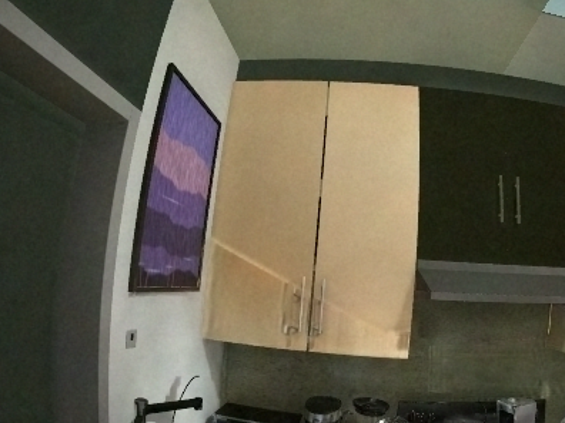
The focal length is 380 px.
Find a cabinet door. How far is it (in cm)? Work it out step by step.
Location: (348, 242)
Opposite edges: (319, 215), (417, 223)
Size in the image = sqrt((417 - 319)^2 + (223 - 215)^2) = 98 px
True size ≈ 40.0 cm
Distance = focal length * true size / size in the image = 380 * 40.0 / 98 = 155.1 cm
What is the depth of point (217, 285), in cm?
154.4
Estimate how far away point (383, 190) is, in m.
1.521
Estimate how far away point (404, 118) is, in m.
1.552
